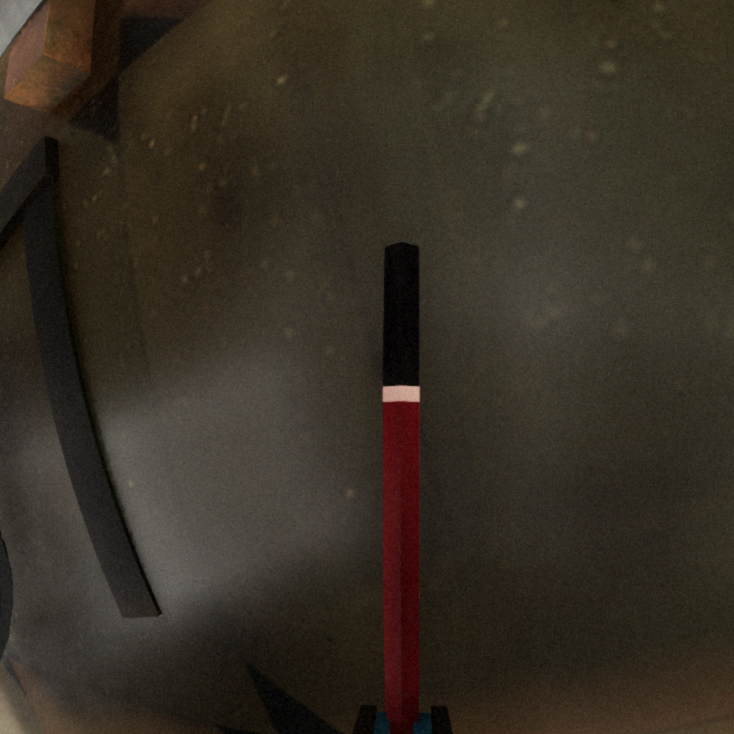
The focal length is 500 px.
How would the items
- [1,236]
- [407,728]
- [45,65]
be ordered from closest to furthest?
[407,728], [45,65], [1,236]

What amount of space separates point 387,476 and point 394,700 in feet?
0.158

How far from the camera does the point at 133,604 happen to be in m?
0.191

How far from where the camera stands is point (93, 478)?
0.194 m

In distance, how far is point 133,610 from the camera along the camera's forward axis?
191 millimetres

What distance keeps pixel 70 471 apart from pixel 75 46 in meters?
0.218

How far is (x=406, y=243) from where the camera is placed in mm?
100

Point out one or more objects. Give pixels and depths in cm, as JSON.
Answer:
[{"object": "red pencil", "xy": [395, 370], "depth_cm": 9.6}, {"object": "black try square", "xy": [95, 494], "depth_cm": 19.5}]

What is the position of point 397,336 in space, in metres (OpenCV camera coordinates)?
(0.006, -0.006, 0.096)

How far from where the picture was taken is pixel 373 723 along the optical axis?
0.084 meters

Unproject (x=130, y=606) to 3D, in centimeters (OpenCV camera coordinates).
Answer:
(-11.1, 10.7, 19.2)

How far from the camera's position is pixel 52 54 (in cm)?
18.1

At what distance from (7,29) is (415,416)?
1.048 feet

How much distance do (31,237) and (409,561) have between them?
244 millimetres

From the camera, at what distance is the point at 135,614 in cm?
19.1

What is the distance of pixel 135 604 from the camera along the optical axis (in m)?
0.190

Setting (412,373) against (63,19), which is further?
(63,19)

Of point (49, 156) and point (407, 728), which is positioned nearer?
point (407, 728)
